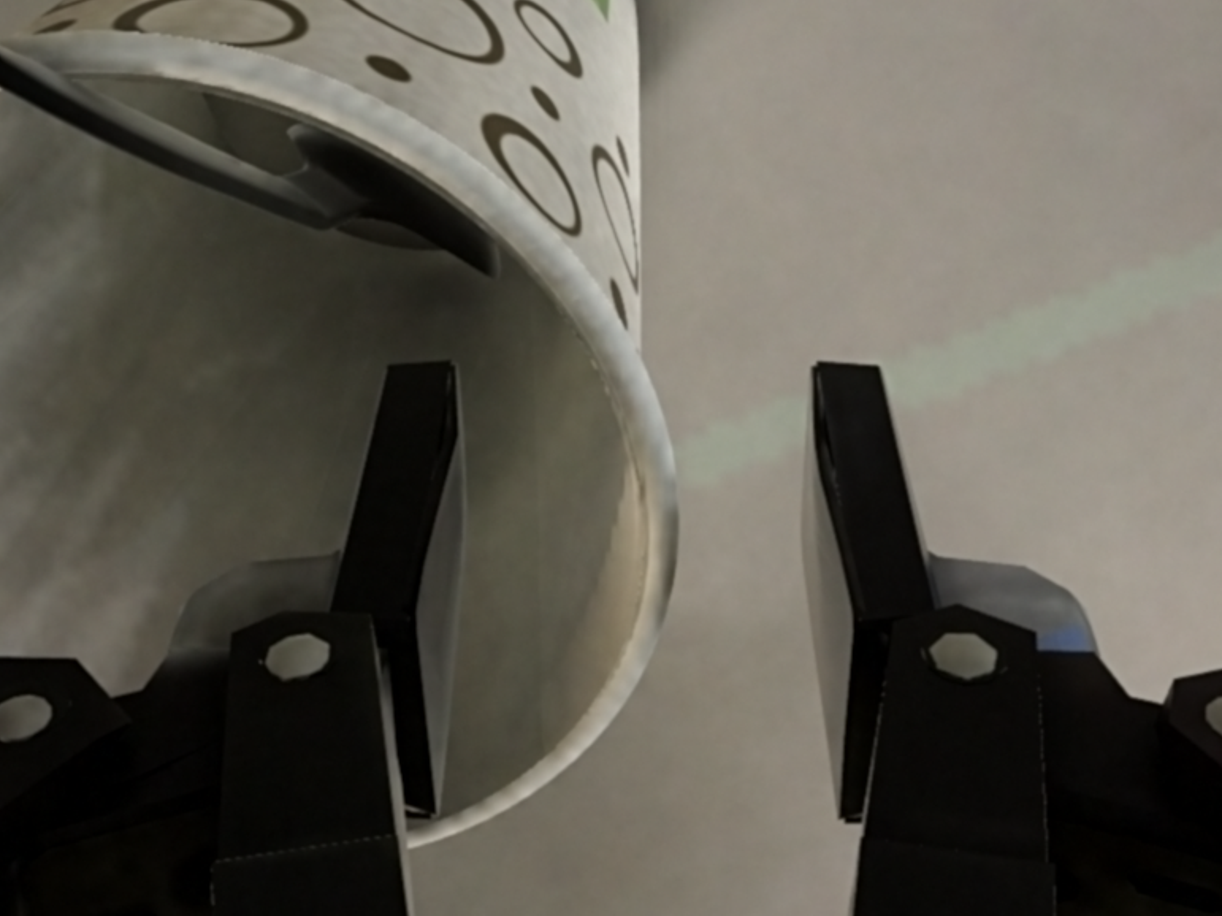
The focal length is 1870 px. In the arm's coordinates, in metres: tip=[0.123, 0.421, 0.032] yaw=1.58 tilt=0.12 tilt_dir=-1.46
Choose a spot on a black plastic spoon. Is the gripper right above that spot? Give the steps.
Black plastic spoon: pixel (336, 198)
Where the gripper would land: (639, 428)
Gap right in the image ~ -0.038 m
Gap up in the image ~ 0.004 m
Image right, in the arm's axes = (cos(yaw), sin(yaw)) = (cos(1.58), sin(1.58)) = (-0.009, 1.000)
Image up, in the arm's axes = (-sin(yaw), cos(yaw)) = (-1.000, -0.009)
Move = gap right * image right + gap up * image up = -0.038 * (-0.009, 1.000) + 0.004 * (-1.000, -0.009) = (-0.004, -0.038) m
Target = tip + move = (0.123, 0.421) + (-0.004, -0.038) = (0.119, 0.383) m
Length of the move = sqrt((-0.004)**2 + (-0.038)**2) = 0.038 m
Lined up (within 0.02 m)? 0.038 >= 0.02, so no
